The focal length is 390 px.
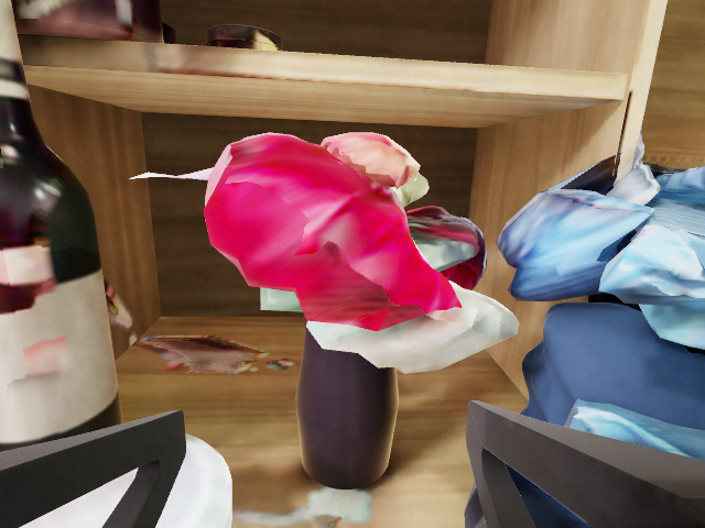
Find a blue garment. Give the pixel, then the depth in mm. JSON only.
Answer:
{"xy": [587, 222], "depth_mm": 213}

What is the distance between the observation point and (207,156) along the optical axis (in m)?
0.460

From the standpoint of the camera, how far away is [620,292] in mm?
151

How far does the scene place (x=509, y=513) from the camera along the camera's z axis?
90 millimetres

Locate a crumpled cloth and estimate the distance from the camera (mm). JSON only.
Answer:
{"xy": [637, 183], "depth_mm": 234}

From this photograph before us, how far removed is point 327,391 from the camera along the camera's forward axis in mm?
227

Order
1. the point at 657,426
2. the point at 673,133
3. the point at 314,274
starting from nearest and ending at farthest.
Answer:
the point at 314,274, the point at 657,426, the point at 673,133

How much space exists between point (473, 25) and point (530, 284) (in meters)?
0.351

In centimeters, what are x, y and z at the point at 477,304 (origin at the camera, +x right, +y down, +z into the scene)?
(5.5, 1.8, 17.3)

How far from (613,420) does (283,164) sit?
17.8 cm

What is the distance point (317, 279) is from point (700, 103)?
0.596 m

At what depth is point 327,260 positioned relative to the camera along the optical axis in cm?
14.1

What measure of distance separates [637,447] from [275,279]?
4.40 inches

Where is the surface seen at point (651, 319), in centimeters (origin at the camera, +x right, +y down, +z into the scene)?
(15.0, 2.8, 19.3)

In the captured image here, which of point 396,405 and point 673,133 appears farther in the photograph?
point 673,133

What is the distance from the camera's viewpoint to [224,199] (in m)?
0.143

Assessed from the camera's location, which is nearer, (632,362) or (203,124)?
(632,362)

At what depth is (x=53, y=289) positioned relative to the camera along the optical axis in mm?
200

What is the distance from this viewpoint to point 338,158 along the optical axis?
171mm
